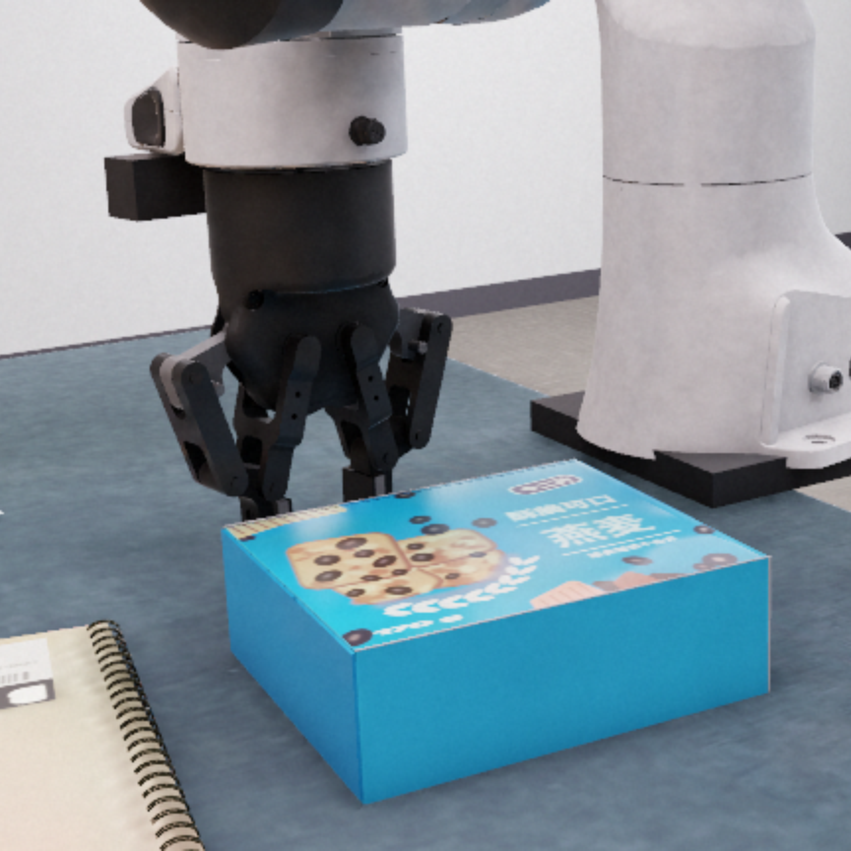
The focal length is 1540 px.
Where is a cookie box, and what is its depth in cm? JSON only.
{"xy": [367, 617], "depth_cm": 50.7}
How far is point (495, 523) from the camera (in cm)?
59.2
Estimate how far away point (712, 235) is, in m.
0.771
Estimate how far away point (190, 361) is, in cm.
58.8
